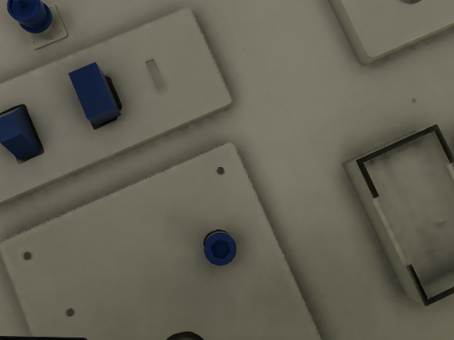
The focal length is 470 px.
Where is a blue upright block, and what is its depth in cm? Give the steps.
Location: (20, 144)
Edge pixels: (6, 112), (24, 157)
Span in the image = √((24 - 6)² + (157 - 112)²) = 48 px
Physical span ≈ 2.1 cm
Distance = focal length × physical span / span in the image = 470 × 2.1 / 48 = 20.6 cm
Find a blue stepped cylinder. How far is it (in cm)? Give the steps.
Location: (34, 19)
Edge pixels: (18, 22), (40, 0)
Span in the image = √((40 - 18)² + (22 - 0)²) = 31 px
Physical span ≈ 1.3 cm
Distance = focal length × physical span / span in the image = 470 × 1.3 / 31 = 19.7 cm
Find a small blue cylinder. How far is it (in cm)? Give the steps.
Location: (220, 253)
Edge pixels: (220, 231), (220, 265)
Span in the image = 265 - 231 = 34 px
Physical span ≈ 1.3 cm
Distance = focal length × physical span / span in the image = 470 × 1.3 / 34 = 18.0 cm
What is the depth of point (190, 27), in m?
0.215
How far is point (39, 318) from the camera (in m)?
0.198
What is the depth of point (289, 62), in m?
0.223
